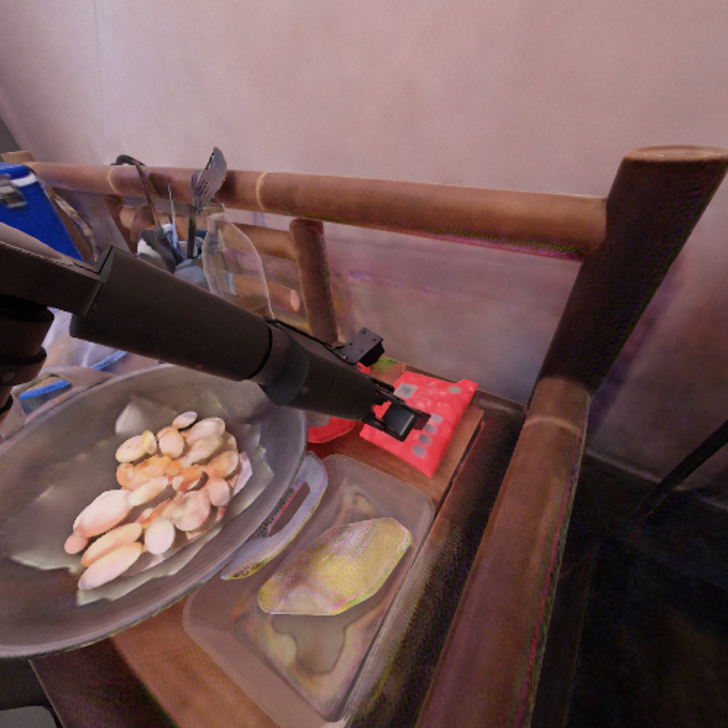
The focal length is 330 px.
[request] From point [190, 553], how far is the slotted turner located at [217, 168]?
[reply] 49.0 centimetres
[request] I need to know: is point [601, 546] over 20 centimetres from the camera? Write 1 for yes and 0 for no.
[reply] 1
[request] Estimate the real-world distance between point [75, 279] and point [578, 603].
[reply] 61.3 centimetres
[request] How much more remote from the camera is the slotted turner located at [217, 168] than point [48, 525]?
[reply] 15.4 centimetres
